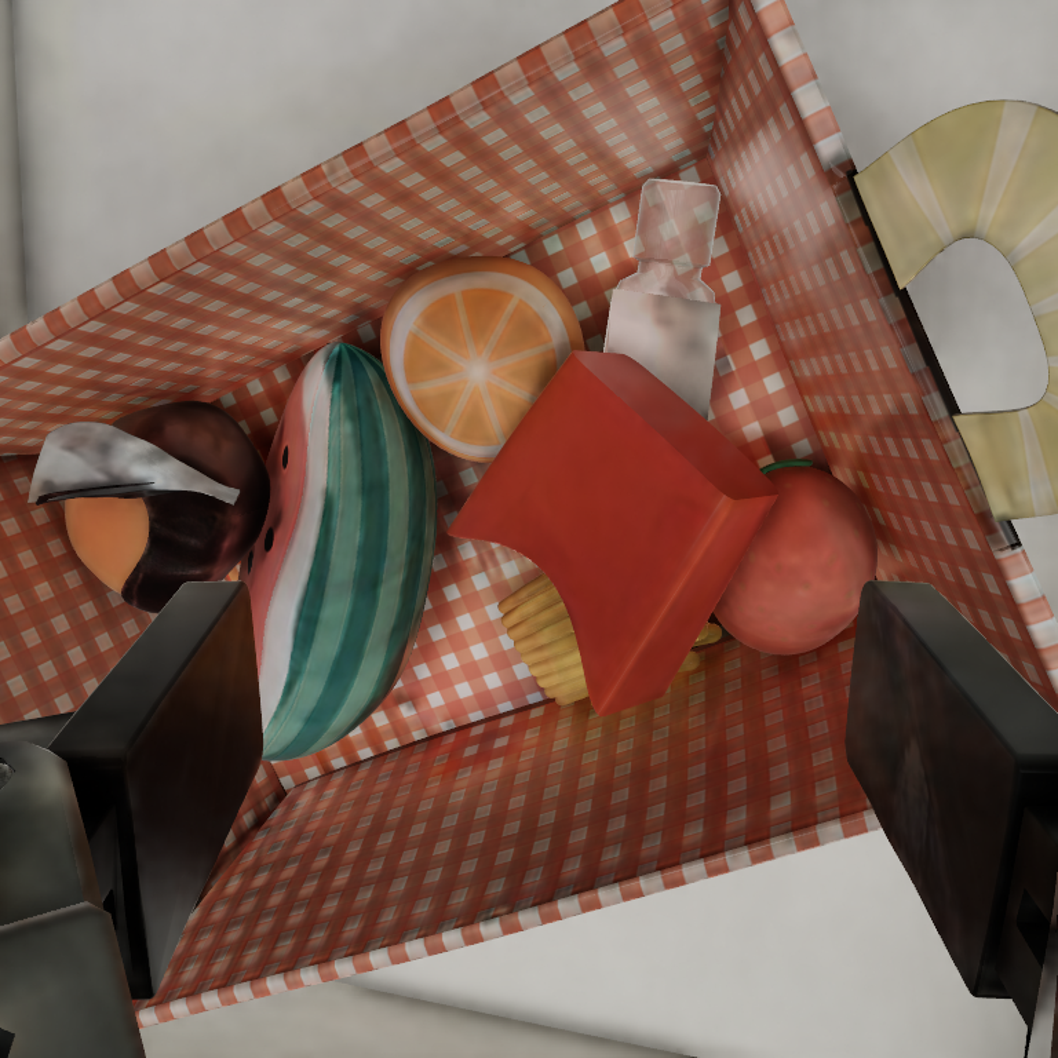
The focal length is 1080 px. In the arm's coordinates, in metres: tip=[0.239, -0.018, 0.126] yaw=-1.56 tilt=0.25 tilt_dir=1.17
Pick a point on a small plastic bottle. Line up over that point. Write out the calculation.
Small plastic bottle: pixel (671, 292)
Where the gripper would land: (674, 454)
Error right in the image: about -0.007 m
Error up in the image: about 0.037 m
Image right, in the arm's axes = (cos(yaw), sin(yaw)) = (cos(-1.56), sin(-1.56)) = (0.011, -1.000)
Image up, in the arm's axes = (-sin(yaw), cos(yaw)) = (1.000, 0.011)
Move = error right * image right + error up * image up = -0.007 * (0.011, -1.000) + 0.037 * (1.000, 0.011) = (0.037, 0.007) m
New position = tip + move = (0.239, -0.018) + (0.037, 0.007) = (0.276, -0.011) m
Distance to move = sqrt(0.037^2 + 0.007^2) = 0.038 m
Lined up already (within 0.02 m)? 0.038 >= 0.02, so no
